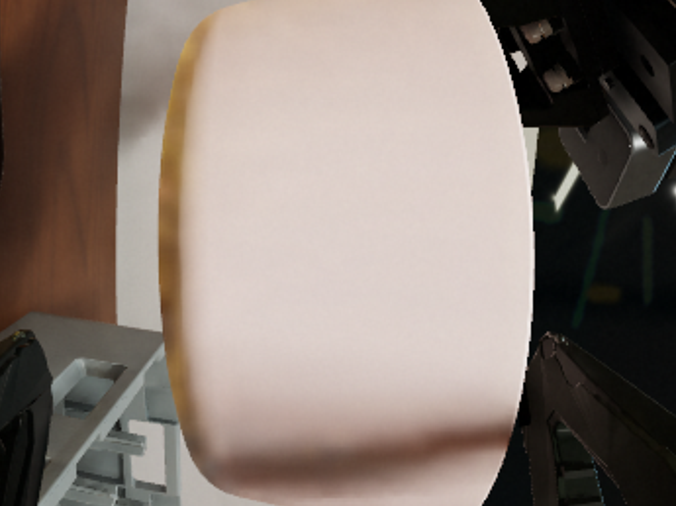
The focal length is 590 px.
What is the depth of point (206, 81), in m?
0.081
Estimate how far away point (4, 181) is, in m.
0.324
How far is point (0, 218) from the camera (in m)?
0.324
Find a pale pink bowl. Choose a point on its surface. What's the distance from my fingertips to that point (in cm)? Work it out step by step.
Where the fingertips would meet: at (282, 373), depth ≈ 9.5 cm
Pale pink bowl: at (400, 271), depth ≈ 7.0 cm
Ahead = object depth − fingertip depth = 7.0 − 9.5 = -2.5 cm
Right of the fingertips ≈ 1.5 cm
Down from the fingertips ≈ -1.7 cm
Total distance = √(ahead² + right² + down²) = √((-2.5)² + 1.5² + (-1.7)²) = 3.4 cm
